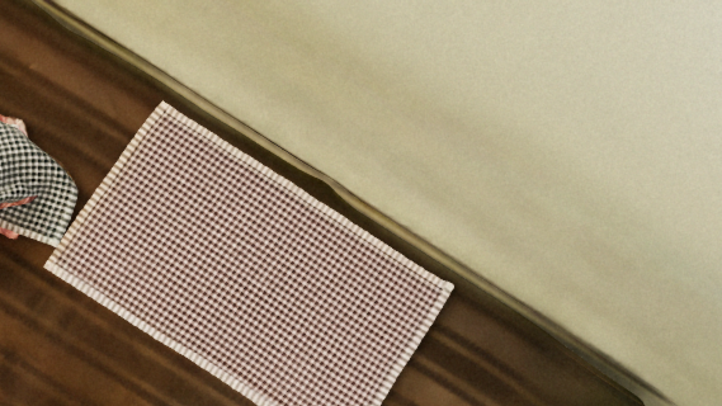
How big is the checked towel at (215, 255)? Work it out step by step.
Actual size: about 51.4 cm
Edge pixels: (102, 182), (399, 374)
Apparent size = sqrt((399 - 102)^2 + (374 - 182)^2) = 354 px
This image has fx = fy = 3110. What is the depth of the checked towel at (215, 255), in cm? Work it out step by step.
Depth = focal length * actual size / apparent size = 3110 * 51.4 / 354 = 451.6 cm
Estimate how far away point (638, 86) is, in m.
3.436
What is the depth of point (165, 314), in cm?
448.1
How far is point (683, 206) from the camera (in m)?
3.707
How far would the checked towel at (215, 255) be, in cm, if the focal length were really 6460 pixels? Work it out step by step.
Depth = focal length * actual size / apparent size = 6460 * 51.4 / 354 = 938.0 cm
